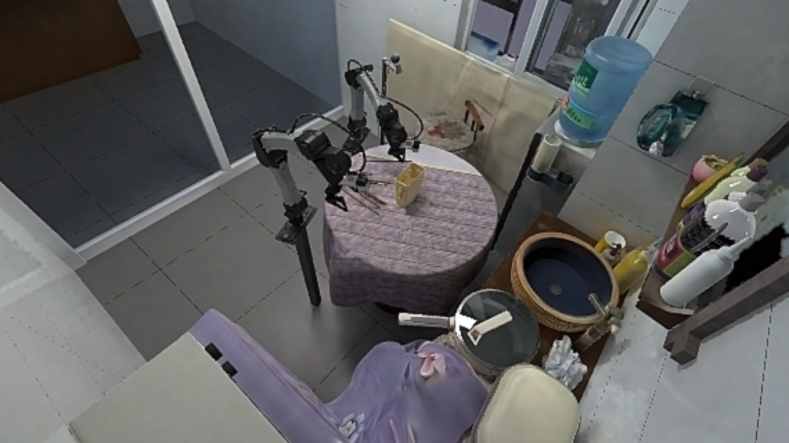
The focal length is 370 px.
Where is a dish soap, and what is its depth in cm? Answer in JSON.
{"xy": [634, 267], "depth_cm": 143.1}
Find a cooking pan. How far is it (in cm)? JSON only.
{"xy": [427, 319], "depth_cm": 128.6}
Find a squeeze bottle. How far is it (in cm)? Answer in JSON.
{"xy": [673, 294], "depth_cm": 86.2}
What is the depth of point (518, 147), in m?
2.327
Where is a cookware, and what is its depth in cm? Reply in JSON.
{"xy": [482, 320], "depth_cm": 125.8}
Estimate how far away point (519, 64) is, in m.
2.072
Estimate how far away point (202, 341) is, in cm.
104.1
